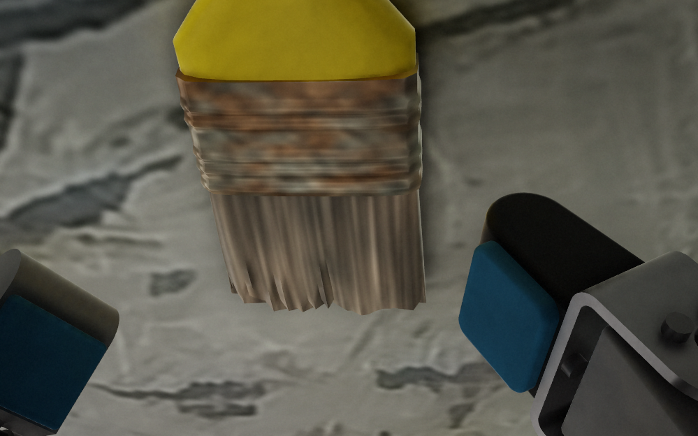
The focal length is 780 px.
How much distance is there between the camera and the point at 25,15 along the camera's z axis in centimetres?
17.3

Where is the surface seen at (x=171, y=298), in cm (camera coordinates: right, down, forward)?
(-5.4, 2.4, 23.6)

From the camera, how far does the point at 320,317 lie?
0.774 feet

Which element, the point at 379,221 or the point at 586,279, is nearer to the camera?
the point at 586,279

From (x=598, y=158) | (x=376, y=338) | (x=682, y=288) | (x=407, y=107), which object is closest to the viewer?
(x=682, y=288)

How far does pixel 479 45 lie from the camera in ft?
0.55

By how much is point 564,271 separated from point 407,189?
0.07m

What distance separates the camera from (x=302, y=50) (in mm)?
158

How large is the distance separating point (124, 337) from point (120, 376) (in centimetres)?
2.4

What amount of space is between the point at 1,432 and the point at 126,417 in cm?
14.0

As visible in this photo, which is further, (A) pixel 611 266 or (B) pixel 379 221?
(B) pixel 379 221

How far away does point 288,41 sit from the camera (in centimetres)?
15.7

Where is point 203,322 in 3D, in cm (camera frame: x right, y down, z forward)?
(-4.5, 3.2, 24.3)

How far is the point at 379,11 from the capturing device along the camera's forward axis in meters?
0.15

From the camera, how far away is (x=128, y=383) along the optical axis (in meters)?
0.27

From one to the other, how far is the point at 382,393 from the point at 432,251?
0.07 m

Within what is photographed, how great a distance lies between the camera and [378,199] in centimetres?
18.4
